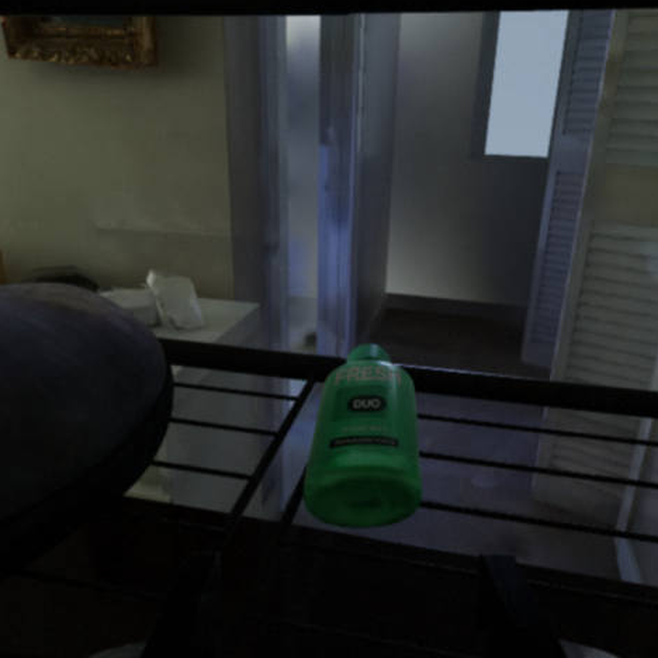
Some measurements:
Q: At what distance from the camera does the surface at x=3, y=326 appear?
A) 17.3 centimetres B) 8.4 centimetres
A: A) 17.3 centimetres
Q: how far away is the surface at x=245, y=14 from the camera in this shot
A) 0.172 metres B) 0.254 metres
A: B) 0.254 metres
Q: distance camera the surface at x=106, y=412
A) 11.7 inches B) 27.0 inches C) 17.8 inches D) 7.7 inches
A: D) 7.7 inches
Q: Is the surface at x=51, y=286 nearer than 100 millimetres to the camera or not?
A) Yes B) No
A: B) No
